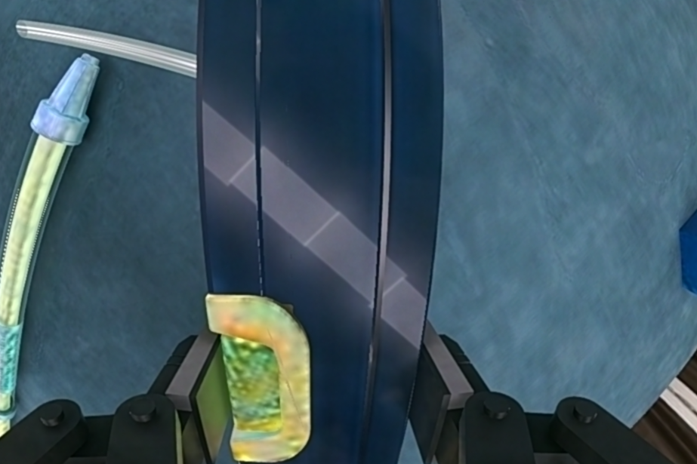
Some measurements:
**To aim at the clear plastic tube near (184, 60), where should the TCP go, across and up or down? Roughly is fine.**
6 centimeters left, then 10 centimeters up

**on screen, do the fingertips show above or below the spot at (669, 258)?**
below

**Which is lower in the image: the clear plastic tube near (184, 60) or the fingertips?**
the fingertips

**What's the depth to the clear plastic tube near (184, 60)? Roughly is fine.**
14 centimeters

